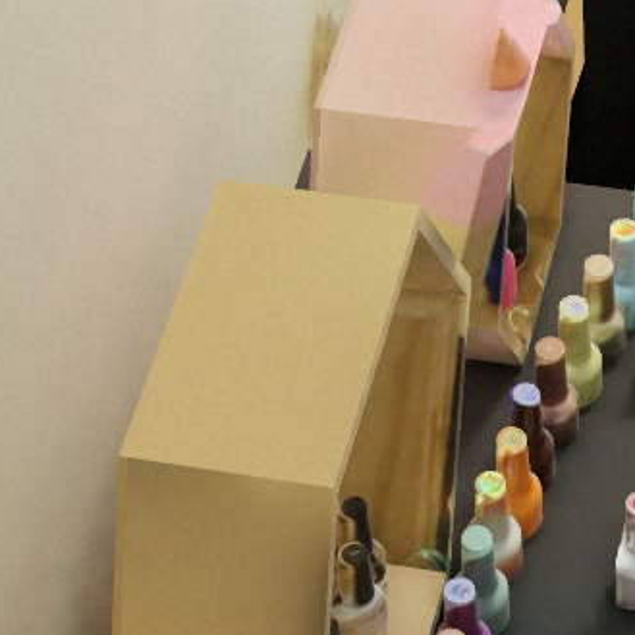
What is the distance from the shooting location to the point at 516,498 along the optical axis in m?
1.694

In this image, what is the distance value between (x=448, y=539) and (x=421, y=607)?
0.039m

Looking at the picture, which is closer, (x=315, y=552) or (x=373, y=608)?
(x=315, y=552)

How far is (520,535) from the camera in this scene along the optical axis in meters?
1.685

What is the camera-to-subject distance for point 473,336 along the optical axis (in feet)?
5.676

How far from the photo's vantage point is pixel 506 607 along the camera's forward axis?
166.8 cm

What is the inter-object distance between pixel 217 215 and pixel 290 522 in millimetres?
176

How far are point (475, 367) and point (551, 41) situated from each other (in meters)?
0.193

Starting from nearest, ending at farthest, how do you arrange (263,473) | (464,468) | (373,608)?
1. (263,473)
2. (373,608)
3. (464,468)

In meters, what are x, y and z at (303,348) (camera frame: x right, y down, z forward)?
(-0.006, 0.014, 1.431)

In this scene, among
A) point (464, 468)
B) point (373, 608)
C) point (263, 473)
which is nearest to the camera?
point (263, 473)

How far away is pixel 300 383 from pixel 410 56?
0.334 meters

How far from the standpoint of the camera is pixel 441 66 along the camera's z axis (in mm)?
1692

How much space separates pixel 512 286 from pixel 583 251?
0.235 feet

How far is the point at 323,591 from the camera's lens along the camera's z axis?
4.577ft

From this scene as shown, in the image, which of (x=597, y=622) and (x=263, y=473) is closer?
(x=263, y=473)

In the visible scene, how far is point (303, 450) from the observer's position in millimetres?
1392

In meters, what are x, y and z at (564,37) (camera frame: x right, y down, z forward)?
(0.142, -0.161, 1.787)

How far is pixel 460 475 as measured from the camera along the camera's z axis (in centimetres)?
175.3

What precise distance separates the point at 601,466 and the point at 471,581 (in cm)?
14.0

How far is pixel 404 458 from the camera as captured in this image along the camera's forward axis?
168.1cm

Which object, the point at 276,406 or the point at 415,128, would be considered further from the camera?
the point at 415,128

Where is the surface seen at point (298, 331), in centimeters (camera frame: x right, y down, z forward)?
(-0.9, 0.6, 143.8)
